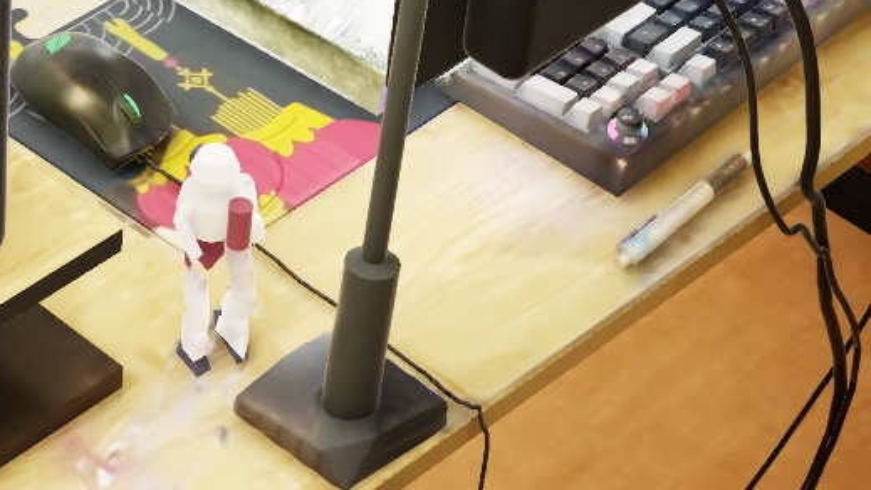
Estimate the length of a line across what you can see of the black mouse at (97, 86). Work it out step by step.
Actual size ≈ 6.1 cm
Edge pixels: (62, 132), (123, 53)
Apparent size = √((123 - 62)² + (132 - 53)²) = 100 px
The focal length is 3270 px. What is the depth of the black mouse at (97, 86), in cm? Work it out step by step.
Depth = focal length · actual size / apparent size = 3270 · 6.1 / 100 = 199.5 cm
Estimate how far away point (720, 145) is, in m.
2.067
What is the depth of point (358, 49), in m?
2.106
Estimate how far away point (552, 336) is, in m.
1.914
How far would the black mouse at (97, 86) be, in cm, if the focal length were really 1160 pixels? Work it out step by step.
Depth = focal length · actual size / apparent size = 1160 · 6.1 / 100 = 70.8 cm
